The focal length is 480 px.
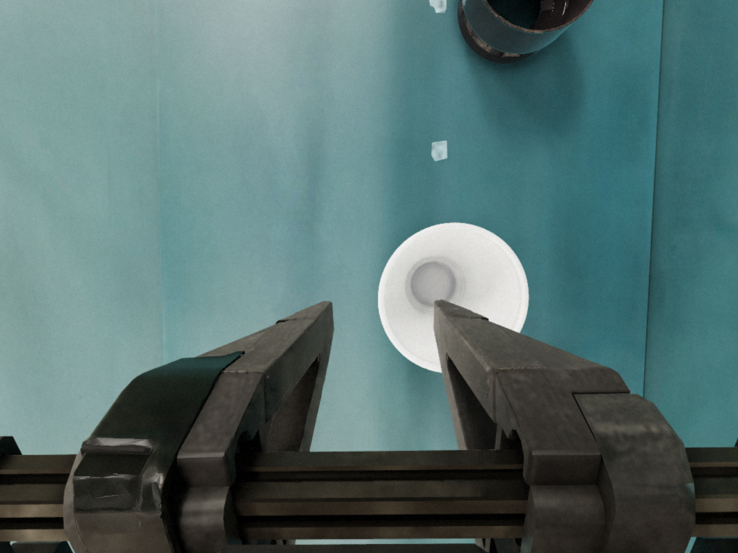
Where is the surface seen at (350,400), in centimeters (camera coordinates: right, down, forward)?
(-1.2, 8.7, 34.3)

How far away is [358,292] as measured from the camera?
0.336 meters

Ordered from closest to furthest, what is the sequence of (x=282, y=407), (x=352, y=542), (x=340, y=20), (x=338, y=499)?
1. (x=338, y=499)
2. (x=282, y=407)
3. (x=340, y=20)
4. (x=352, y=542)

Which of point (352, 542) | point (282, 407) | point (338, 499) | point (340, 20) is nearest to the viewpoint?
point (338, 499)

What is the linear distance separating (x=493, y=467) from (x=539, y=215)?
11.07 inches

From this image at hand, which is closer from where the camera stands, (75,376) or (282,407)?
(282,407)

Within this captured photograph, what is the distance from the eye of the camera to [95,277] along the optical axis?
1.094ft

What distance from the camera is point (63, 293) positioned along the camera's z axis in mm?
334

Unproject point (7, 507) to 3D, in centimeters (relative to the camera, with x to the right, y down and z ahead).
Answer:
(-5.8, 3.7, 7.9)

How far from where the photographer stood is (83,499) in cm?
7.0

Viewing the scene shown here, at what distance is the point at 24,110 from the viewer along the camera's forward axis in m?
0.323

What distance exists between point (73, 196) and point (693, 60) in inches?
17.03

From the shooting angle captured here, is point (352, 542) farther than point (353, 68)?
Yes

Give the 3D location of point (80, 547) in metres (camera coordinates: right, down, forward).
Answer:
(-0.042, 0.040, 0.073)

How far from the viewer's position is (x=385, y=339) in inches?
13.38

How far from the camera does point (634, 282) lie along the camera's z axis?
33.8 centimetres

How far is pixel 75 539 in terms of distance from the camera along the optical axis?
72 millimetres

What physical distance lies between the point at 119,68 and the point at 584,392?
0.349 m

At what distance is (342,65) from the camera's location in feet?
1.058

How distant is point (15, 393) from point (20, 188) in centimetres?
13.9

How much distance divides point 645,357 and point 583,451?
12.76 inches

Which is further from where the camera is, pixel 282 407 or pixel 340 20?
pixel 340 20

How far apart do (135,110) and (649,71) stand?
34.9cm
